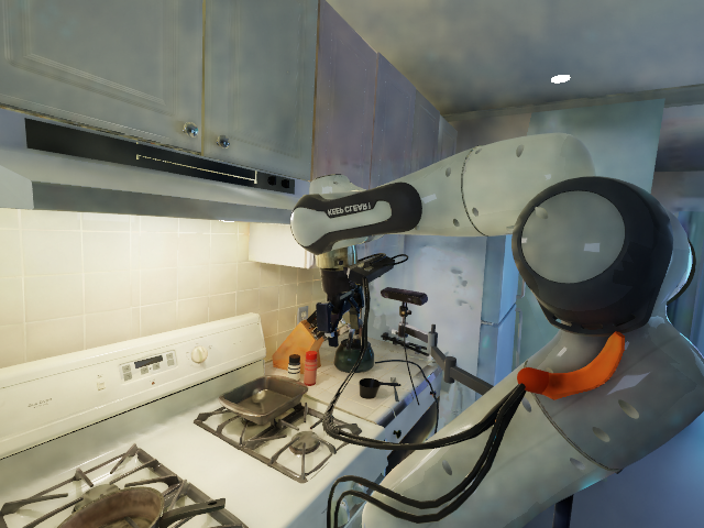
Query: How long would a straight line from the dark baking pan near (284, 391) to the burner grate near (250, 448) be (inches)? Reply in plain English.
Result: Straight-line distance, the dark baking pan near (284, 391) to the burner grate near (250, 448): 10.2 inches.
Query: Give the depth of the burner grate near (250, 448) relative to the camera. Report lengths in inches. Reply in plain English.
Result: From the lens, the burner grate near (250, 448) is about 35.9 inches away.
Query: Answer this for the image: the surface at (303, 21) closer to the camera than the surface at (303, 295)?
Result: Yep
Query: Length of the straight line joining the surface at (150, 173) and the surface at (319, 295) (inches)? Reply in plain English.
Result: Straight-line distance, the surface at (150, 173) to the surface at (319, 295): 43.5 inches.
Query: Estimate the camera's range to the dark baking pan near (284, 391). Report lengths in inches. Reply in plain English.
Result: The dark baking pan near (284, 391) lies at roughly 45.7 inches from the camera.
Query: Now find how far the surface at (369, 508) is from the surface at (303, 295). Report lengths in inches. Reply in plain English.
Result: The real-world distance between the surface at (303, 295) and the surface at (369, 508) is approximately 51.7 inches.
Query: Work out how far the surface at (303, 21) is from the surface at (356, 385). Report lengths in inches. Reply in plain English.
Result: The actual distance between the surface at (303, 21) and the surface at (356, 385) is close to 49.6 inches.
Query: If you measured from the camera, how much farther would the surface at (123, 98) be than the surface at (369, 508) (inches)? Reply in plain English.
Result: The extra depth of the surface at (123, 98) over the surface at (369, 508) is 13.4 inches.
